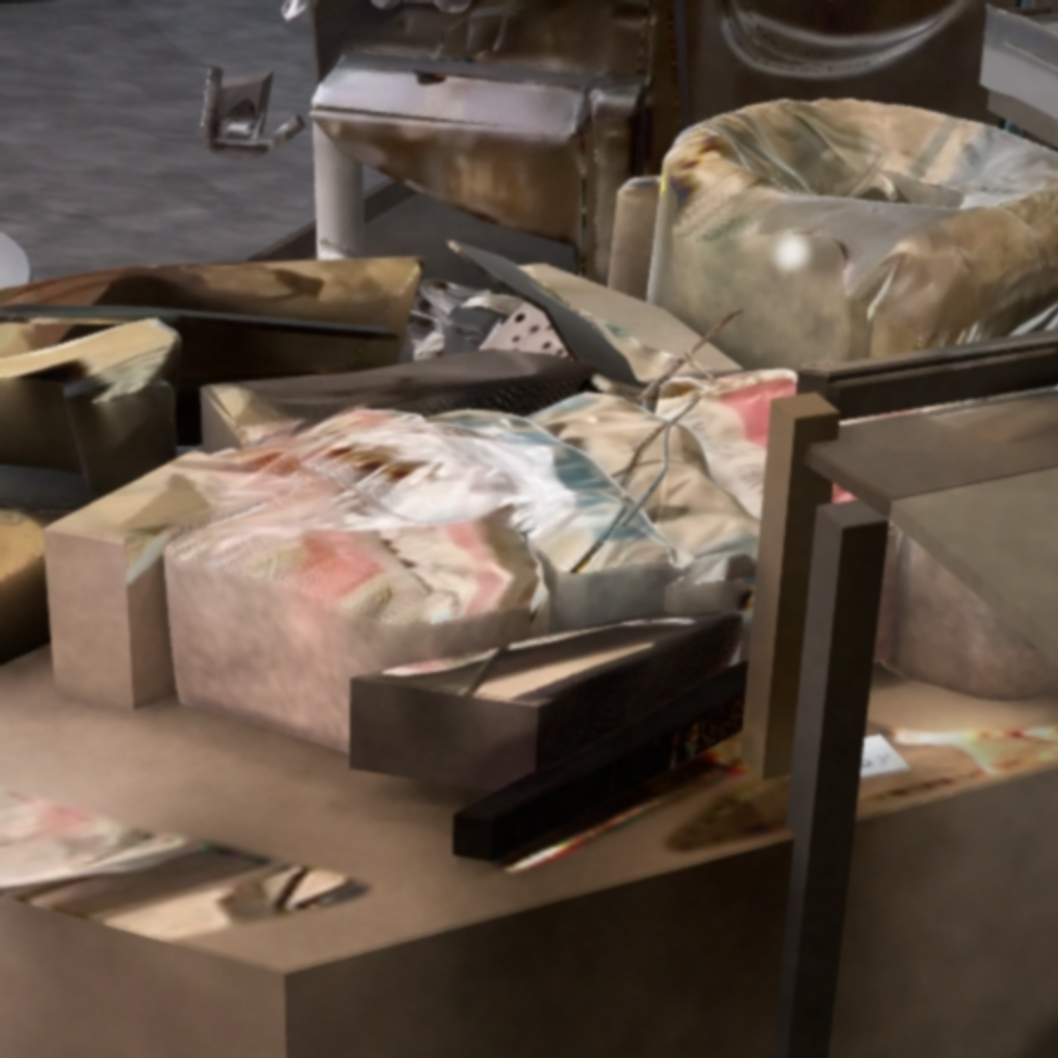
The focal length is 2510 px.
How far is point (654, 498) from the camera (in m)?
1.622
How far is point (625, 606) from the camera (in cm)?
155.5
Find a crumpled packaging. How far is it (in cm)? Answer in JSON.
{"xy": [421, 588], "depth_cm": 149.8}
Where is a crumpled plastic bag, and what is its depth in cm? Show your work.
Position in the image: (401, 475)
Endpoints: (298, 457), (539, 486)
Span in the image = √((539 - 298)² + (486 - 457)²) = 243 px
Physical span ≈ 15.8 cm
Depth = focal length × physical span / span in the image = 2510 × 15.8 / 243 = 163.2 cm
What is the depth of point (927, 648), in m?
1.662
